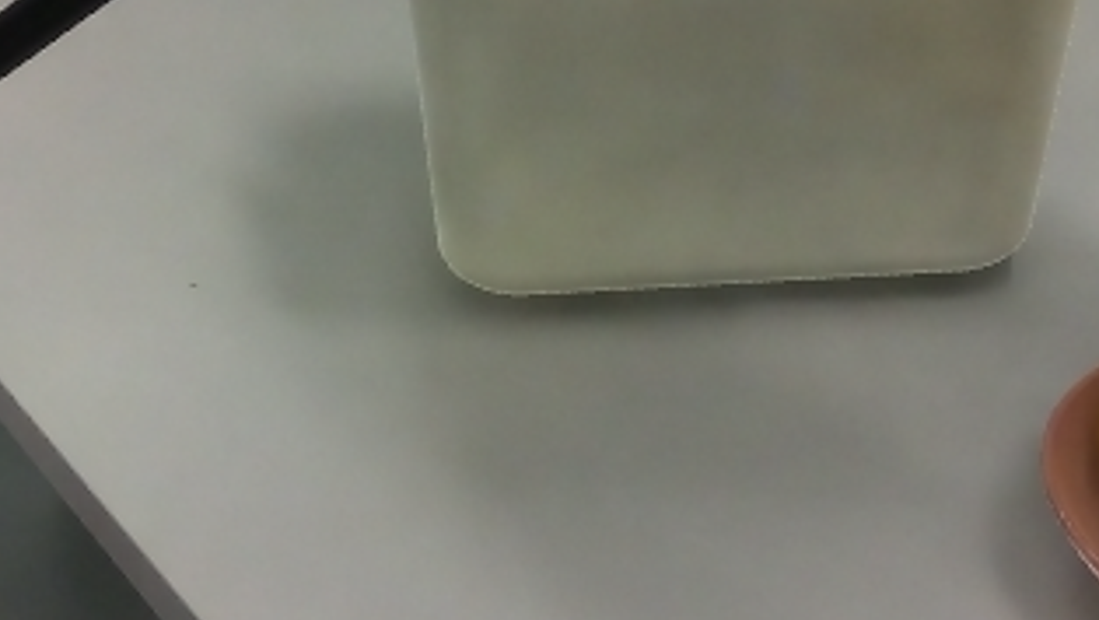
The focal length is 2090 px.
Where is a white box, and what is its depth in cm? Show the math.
Pixel: (859, 64)
Opposite edges: (416, 65), (1070, 30)
Size in pixels = sqrt((1070 - 416)**2 + (65 - 30)**2) = 655 px
Real size ~ 23.1 cm
Depth = focal length * real size / size in pixels = 2090 * 23.1 / 655 = 73.7 cm
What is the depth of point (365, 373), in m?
0.751
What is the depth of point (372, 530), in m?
0.665
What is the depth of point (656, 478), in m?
0.685
